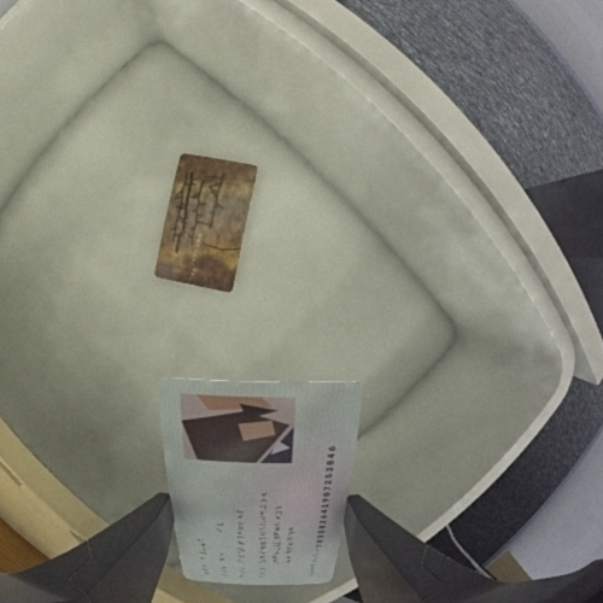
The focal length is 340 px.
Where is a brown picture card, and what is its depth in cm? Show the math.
Pixel: (214, 202)
Opposite edges: (192, 284), (218, 159)
Size in the image = sqrt((218 - 192)^2 + (284 - 159)^2) = 128 px
Physical size: about 8.5 cm
Distance = focal length * physical size / size in the image = 340 * 8.5 / 128 = 22.6 cm
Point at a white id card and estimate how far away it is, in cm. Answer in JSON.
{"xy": [238, 451], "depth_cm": 8.4}
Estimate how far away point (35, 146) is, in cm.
20.4
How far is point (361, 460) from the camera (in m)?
0.202
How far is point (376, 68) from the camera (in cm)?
10.4
